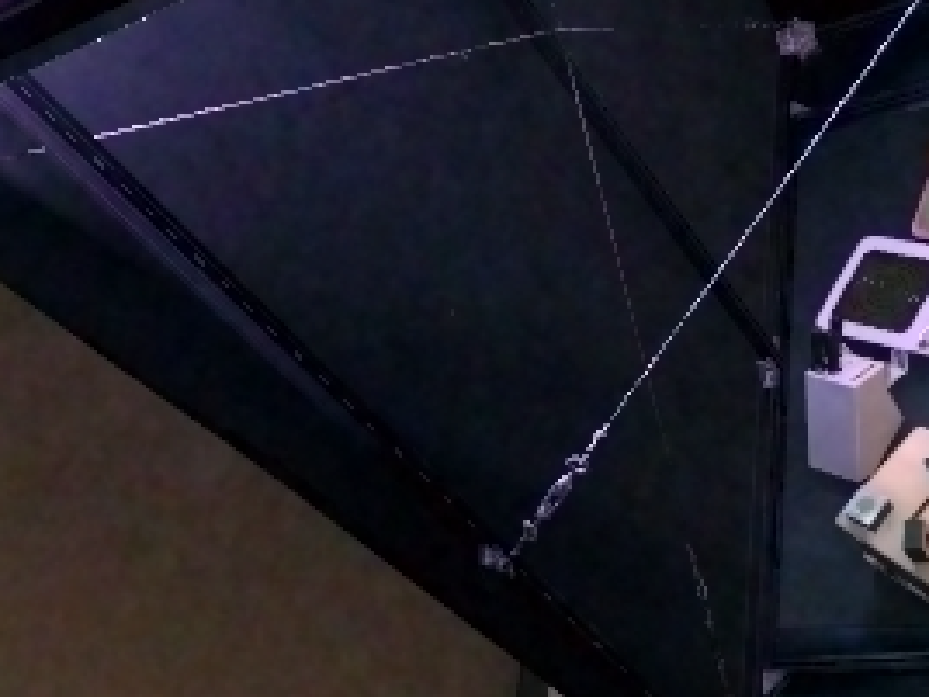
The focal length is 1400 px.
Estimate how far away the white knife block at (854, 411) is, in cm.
173.1
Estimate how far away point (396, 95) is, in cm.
123.1
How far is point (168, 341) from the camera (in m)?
0.95
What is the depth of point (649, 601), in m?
1.49
